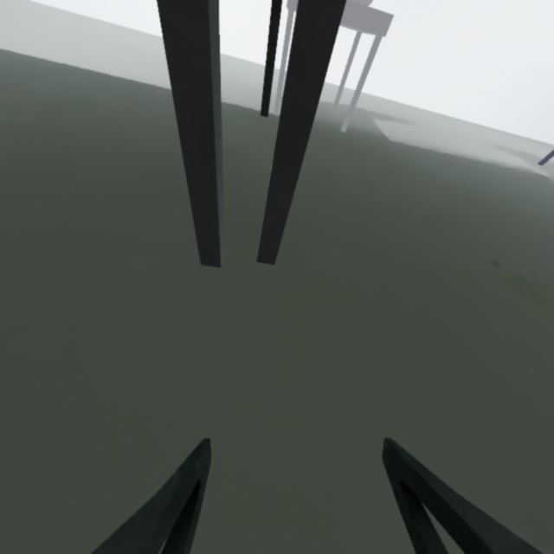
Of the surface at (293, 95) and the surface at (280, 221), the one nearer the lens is the surface at (293, 95).
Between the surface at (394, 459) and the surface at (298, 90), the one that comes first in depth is the surface at (394, 459).
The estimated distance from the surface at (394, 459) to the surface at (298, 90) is 31 cm.
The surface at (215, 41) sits 19 cm from the camera.
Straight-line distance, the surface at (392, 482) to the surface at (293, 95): 32 cm.
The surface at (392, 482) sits 10 cm from the camera.
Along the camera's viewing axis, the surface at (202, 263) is 40 cm out.
